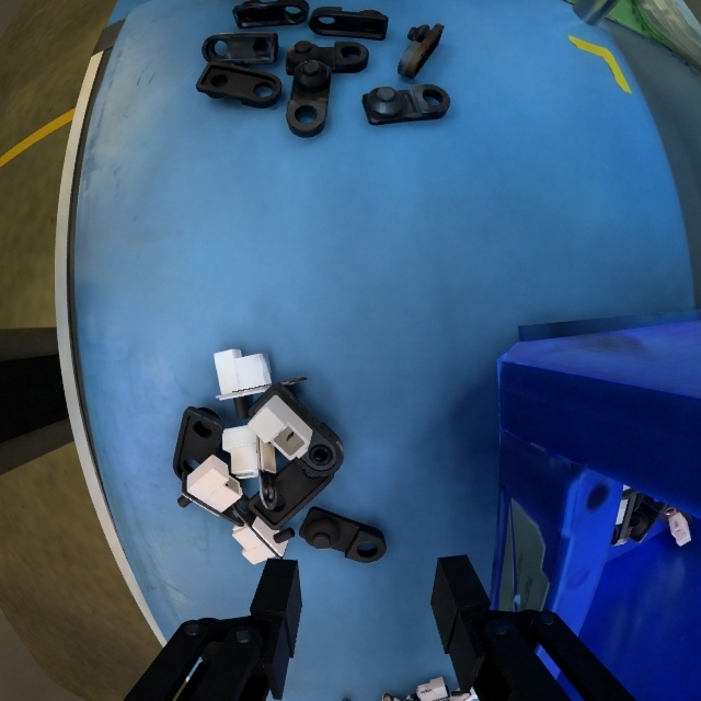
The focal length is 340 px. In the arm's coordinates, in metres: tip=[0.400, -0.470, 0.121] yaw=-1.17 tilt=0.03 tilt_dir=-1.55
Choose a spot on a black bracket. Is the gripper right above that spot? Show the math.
Black bracket: at (338, 537)
Spot straight below the gripper: (355, 461)
Gap right in the picture ≈ -0.009 m
Gap up in the picture ≈ -0.039 m
Picture right, in the arm's axes = (cos(yaw), sin(yaw)) = (cos(-1.17), sin(-1.17)) = (0.390, -0.921)
Picture up, in the arm's axes = (-sin(yaw), cos(yaw)) = (0.921, 0.390)
Move = gap right × picture right + gap up × picture up = -0.009 × (0.390, -0.921) + (-0.039) × (0.921, 0.390) = (-0.039, -0.007) m
Target = tip + move = (0.400, -0.470) + (-0.039, -0.007) = (0.361, -0.477) m
Length of the move = √((-0.039)² + (-0.007)²) = 0.040 m
Lined up (within 0.02 m)? 0.040 ≥ 0.02, so no
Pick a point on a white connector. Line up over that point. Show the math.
White connector: at (299, 431)
Spot straight below the gripper: (355, 461)
Gap right in the picture ≈ -0.024 m
Gap up in the picture ≈ 0.026 m
Picture right, in the arm's axes = (cos(yaw), sin(yaw)) = (cos(-1.17), sin(-1.17)) = (0.390, -0.921)
Picture up, in the arm's axes = (-sin(yaw), cos(yaw)) = (0.921, 0.390)
Move = gap right × picture right + gap up × picture up = -0.024 × (0.390, -0.921) + 0.026 × (0.921, 0.390) = (0.015, 0.032) m
Target = tip + move = (0.400, -0.470) + (0.015, 0.032) = (0.415, -0.438) m
Length of the move = √(0.015² + 0.032²) = 0.035 m
Lined up to begin with (within 0.02 m)? 0.035 ≥ 0.02, so no
